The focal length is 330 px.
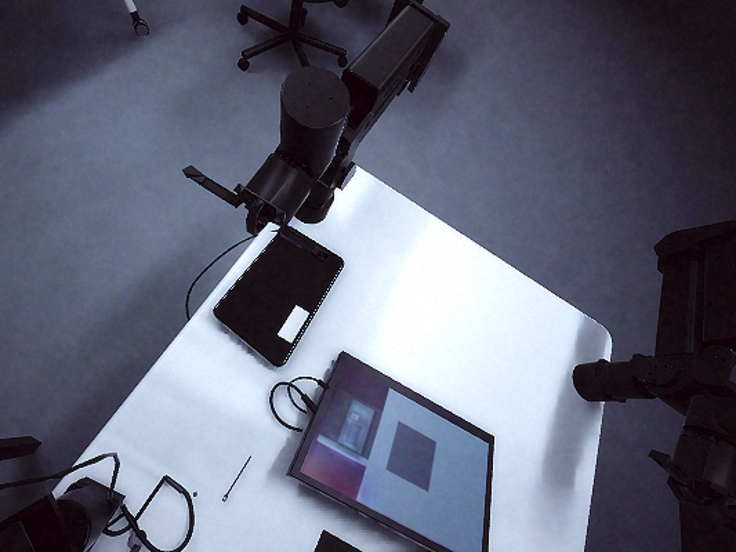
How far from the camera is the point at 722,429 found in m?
0.423

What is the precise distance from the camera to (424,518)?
41.9 cm

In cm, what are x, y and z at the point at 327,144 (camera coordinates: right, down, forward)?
(-4.0, -12.5, 31.1)

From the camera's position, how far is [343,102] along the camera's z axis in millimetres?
292

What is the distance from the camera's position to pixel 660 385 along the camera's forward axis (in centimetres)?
50.2

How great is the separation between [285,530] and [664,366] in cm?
57.1

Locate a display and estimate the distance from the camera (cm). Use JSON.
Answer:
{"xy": [369, 414], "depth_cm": 45.8}

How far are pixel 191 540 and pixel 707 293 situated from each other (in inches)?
30.99

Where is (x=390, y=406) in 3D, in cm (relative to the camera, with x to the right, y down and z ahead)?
(2.8, 18.8, 47.7)

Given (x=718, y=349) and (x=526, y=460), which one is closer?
(x=718, y=349)

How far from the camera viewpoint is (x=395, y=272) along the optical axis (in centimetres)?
58.8

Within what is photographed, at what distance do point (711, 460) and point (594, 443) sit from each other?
211 millimetres

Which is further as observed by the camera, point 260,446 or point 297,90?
point 260,446

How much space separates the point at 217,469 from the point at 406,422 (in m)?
0.257

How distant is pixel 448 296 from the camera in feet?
1.998

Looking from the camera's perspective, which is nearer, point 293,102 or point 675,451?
point 293,102

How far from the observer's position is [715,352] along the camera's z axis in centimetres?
47.2

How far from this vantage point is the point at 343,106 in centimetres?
29.1
